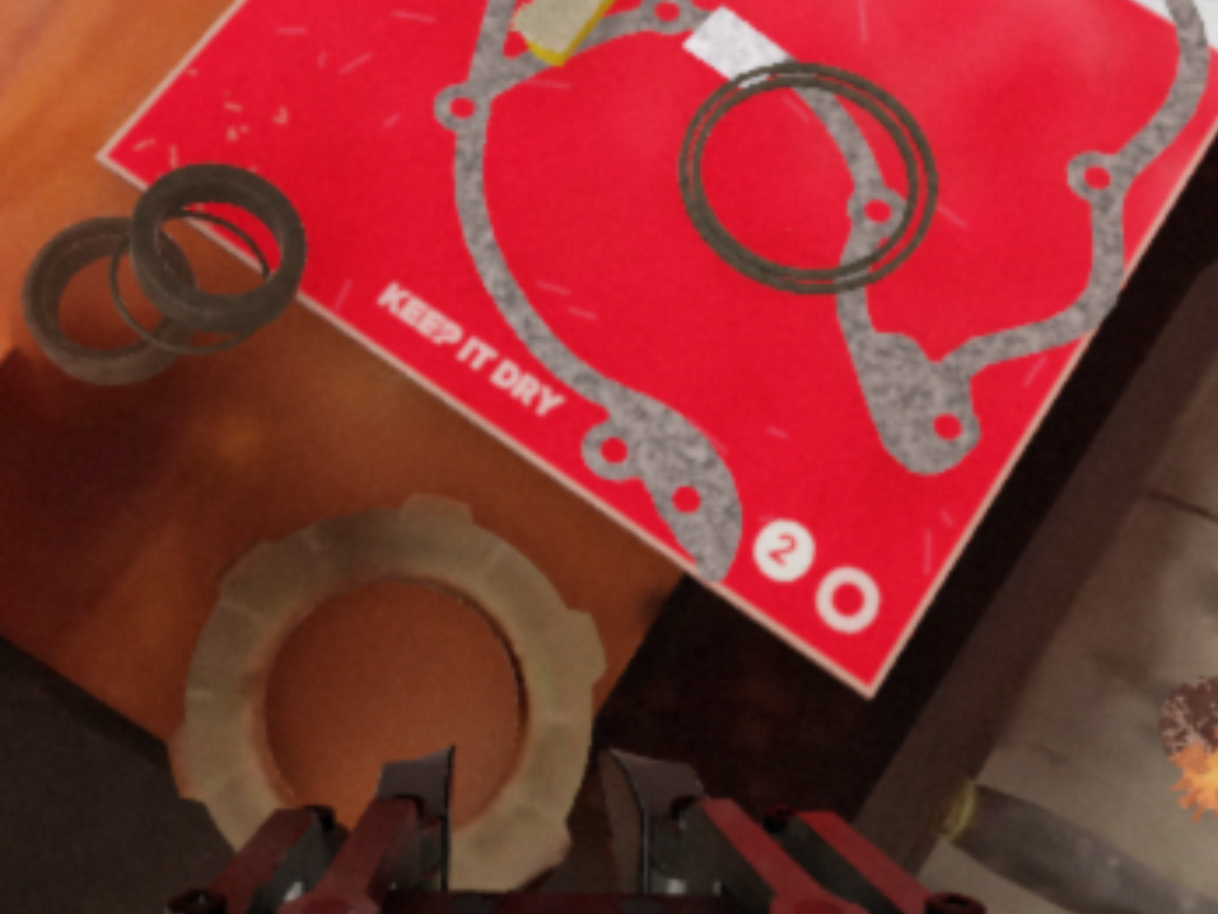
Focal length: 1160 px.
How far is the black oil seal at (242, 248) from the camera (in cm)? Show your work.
Real span ≈ 4.0 cm
Edge pixels: (130, 248), (307, 248)
Apparent span = 307 - 130 = 177 px
Depth = focal length * real span / apparent span = 1160 * 4.0 / 177 = 26.2 cm
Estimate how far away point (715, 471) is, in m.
0.274
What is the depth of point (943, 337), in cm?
28.6
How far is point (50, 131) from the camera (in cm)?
29.9
